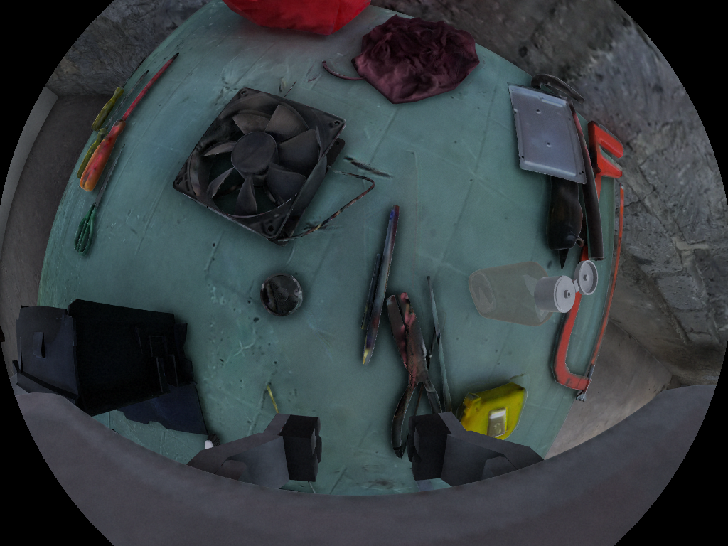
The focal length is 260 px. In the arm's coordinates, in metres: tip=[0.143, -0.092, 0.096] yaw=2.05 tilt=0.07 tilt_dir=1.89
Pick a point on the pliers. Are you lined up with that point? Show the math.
Pliers: at (414, 338)
Spot straight below the gripper: (351, 347)
Offset right in the image ≈ 0.054 m
Offset up in the image ≈ 0.008 m
Image right, in the arm's axes = (cos(yaw), sin(yaw)) = (cos(2.05), sin(2.05)) = (-0.461, 0.887)
Image up, in the arm's axes = (-sin(yaw), cos(yaw)) = (-0.887, -0.461)
Move = offset right × image right + offset up × image up = 0.054 × (-0.461, 0.887) + 0.008 × (-0.887, -0.461) = (-0.032, 0.044) m
New position = tip + move = (0.143, -0.092) + (-0.032, 0.044) = (0.111, -0.048) m
Distance to move = √((-0.032)² + 0.044²) = 0.054 m
Lined up (within 0.02 m)? 0.054 ≥ 0.02, so no
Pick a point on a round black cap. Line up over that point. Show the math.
Round black cap: at (280, 291)
Spot straight below the gripper: (351, 347)
Offset right in the image ≈ -0.060 m
Offset up in the image ≈ 0.049 m
Image right, in the arm's axes = (cos(yaw), sin(yaw)) = (cos(2.05), sin(2.05)) = (-0.461, 0.887)
Image up, in the arm's axes = (-sin(yaw), cos(yaw)) = (-0.887, -0.461)
Move = offset right × image right + offset up × image up = -0.060 × (-0.461, 0.887) + 0.049 × (-0.887, -0.461) = (-0.016, -0.076) m
New position = tip + move = (0.143, -0.092) + (-0.016, -0.076) = (0.127, -0.168) m
Distance to move = √((-0.016)² + (-0.076)²) = 0.078 m
Lined up before the move (within 0.02 m)? 0.078 ≥ 0.02, so no
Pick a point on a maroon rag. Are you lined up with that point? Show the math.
Maroon rag: at (414, 59)
Spot straight below the gripper: (351, 347)
Offset right in the image ≈ 0.068 m
Offset up in the image ≈ 0.307 m
Image right, in the arm's axes = (cos(yaw), sin(yaw)) = (cos(2.05), sin(2.05)) = (-0.461, 0.887)
Image up, in the arm's axes = (-sin(yaw), cos(yaw)) = (-0.887, -0.461)
Move = offset right × image right + offset up × image up = 0.068 × (-0.461, 0.887) + 0.307 × (-0.887, -0.461) = (-0.304, -0.081) m
New position = tip + move = (0.143, -0.092) + (-0.304, -0.081) = (-0.161, -0.173) m
Distance to move = √((-0.304)² + (-0.081)²) = 0.315 m
Lined up (within 0.02 m)? 0.315 ≥ 0.02, so no
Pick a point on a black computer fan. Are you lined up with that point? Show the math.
Black computer fan: at (279, 156)
Spot straight below the gripper: (351, 347)
Offset right in the image ≈ -0.064 m
Offset up in the image ≈ 0.165 m
Image right, in the arm's axes = (cos(yaw), sin(yaw)) = (cos(2.05), sin(2.05)) = (-0.461, 0.887)
Image up, in the arm's axes = (-sin(yaw), cos(yaw)) = (-0.887, -0.461)
Move = offset right × image right + offset up × image up = -0.064 × (-0.461, 0.887) + 0.165 × (-0.887, -0.461) = (-0.117, -0.133) m
New position = tip + move = (0.143, -0.092) + (-0.117, -0.133) = (0.026, -0.225) m
Distance to move = √((-0.117)² + (-0.133)²) = 0.177 m
Lined up (within 0.02 m)? 0.177 ≥ 0.02, so no
